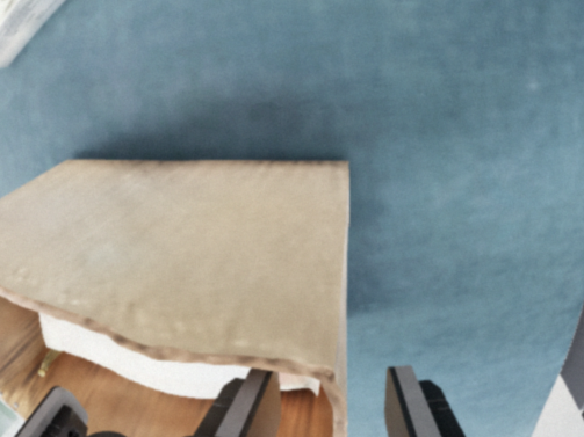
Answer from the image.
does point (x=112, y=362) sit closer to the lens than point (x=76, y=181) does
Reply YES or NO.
YES
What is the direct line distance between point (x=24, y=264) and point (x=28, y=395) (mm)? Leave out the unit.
164
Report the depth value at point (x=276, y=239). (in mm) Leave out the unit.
118
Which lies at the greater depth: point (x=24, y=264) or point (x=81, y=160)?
point (x=81, y=160)
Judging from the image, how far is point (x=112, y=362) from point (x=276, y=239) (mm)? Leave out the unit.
125
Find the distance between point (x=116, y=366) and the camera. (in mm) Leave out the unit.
161
